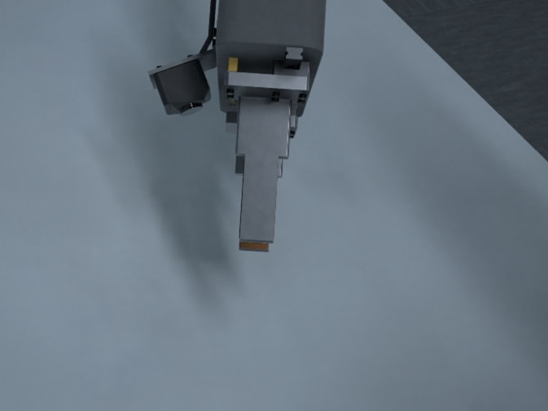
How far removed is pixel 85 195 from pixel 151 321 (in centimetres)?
10.4

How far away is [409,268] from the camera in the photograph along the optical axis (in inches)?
21.44

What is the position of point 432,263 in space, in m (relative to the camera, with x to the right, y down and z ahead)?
(0.097, 0.035, 0.551)

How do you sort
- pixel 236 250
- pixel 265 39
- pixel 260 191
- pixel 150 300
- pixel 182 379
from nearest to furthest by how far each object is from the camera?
pixel 265 39 < pixel 260 191 < pixel 182 379 < pixel 150 300 < pixel 236 250

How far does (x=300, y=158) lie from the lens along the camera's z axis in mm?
603

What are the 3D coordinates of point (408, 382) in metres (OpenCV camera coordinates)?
(0.072, 0.095, 0.485)

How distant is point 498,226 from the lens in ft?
1.914

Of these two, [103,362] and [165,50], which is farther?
[165,50]

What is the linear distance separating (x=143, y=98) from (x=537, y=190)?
27.7 centimetres

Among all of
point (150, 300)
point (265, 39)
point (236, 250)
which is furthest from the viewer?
point (236, 250)

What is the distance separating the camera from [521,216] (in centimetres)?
59.4

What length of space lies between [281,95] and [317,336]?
15.4 cm

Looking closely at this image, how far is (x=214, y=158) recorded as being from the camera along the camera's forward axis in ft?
1.936

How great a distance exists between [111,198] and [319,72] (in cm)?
20.7

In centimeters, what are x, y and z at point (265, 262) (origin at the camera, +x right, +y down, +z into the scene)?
(-0.5, 3.4, 53.1)

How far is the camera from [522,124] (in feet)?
6.655

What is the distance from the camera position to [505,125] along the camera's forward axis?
2.173 ft

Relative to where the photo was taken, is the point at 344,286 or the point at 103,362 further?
the point at 344,286

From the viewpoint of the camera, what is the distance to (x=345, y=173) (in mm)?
598

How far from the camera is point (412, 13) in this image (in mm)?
2300

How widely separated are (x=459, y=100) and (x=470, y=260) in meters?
0.165

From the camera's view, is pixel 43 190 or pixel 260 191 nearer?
pixel 260 191

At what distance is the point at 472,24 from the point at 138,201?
6.260ft
